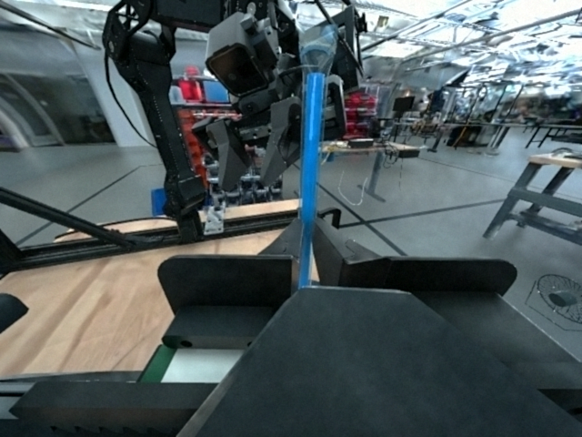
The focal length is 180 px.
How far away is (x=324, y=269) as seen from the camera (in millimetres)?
82

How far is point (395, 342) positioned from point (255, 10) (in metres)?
0.308

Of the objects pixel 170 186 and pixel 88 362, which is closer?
pixel 88 362

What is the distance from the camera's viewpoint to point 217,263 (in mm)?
38

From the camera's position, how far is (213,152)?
0.821 ft

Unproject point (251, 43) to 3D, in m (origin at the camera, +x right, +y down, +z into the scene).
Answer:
(-0.034, -0.150, 0.156)

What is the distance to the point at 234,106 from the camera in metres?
0.202

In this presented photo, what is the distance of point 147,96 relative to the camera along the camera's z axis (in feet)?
1.089

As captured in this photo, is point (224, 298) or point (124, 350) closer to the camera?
point (224, 298)

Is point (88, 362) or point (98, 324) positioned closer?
point (88, 362)

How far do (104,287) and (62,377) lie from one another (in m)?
0.467

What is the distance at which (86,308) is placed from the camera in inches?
12.78

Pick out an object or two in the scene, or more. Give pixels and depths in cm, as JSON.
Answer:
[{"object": "blue straw", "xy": [315, 97], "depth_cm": 7.8}]

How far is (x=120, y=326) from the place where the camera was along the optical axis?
29.8cm

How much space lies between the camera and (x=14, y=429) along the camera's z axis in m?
0.033

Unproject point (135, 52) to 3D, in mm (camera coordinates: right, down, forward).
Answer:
(-249, -265, 291)

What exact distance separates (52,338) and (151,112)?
40.7cm

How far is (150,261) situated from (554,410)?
545 millimetres
